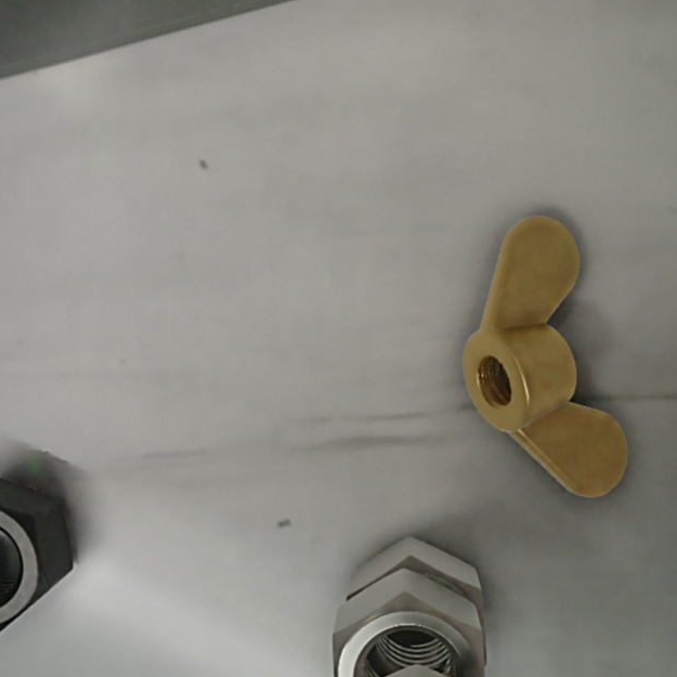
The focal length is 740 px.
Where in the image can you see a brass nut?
(526, 388)

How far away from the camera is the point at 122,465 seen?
0.466 feet

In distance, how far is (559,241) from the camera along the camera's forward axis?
0.128 metres

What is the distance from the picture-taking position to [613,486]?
0.424ft

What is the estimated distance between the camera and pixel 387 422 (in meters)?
0.137

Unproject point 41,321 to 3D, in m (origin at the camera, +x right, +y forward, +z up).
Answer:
(-0.056, 0.141, 0.003)

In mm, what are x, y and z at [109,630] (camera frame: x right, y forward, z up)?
(-44, 145, -57)

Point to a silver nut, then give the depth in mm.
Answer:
(453, 623), 114 mm

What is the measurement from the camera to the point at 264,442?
0.140 m

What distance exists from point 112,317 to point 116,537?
4.2 cm

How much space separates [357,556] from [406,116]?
82mm

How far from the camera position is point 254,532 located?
141 millimetres

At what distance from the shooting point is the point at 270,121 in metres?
0.135

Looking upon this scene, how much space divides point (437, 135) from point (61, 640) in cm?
12.0

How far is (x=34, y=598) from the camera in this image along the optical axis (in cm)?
13.2

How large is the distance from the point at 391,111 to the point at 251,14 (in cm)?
3.1
